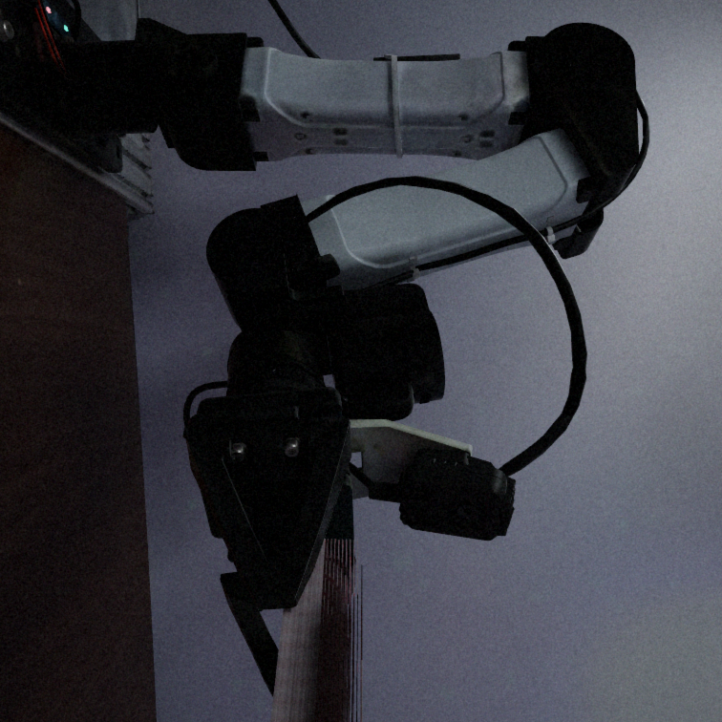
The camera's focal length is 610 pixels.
The real-world distance between the point at (430, 12) and the point at (219, 204) is approximately three hundred ten millimetres.
The real-world distance between the point at (309, 332) and the point at (176, 543) is approximately four hundred forty-four millimetres.
The real-world distance between the point at (598, 392) and the point at (702, 524) is approximately two hundred one millimetres.
The point at (430, 12) appears at a camera distance of six hundred eighty-nine millimetres.
Measured from the camera, the closer of the point at (309, 332) and the point at (176, 543) is the point at (309, 332).
The point at (598, 392) appears at a camera distance of seven hundred three millimetres.
The picture puts the point at (702, 524) at a depth of seven hundred seven millimetres.
From the viewpoint of this photo, the point at (219, 204) is six hundred ninety-eight millimetres away.
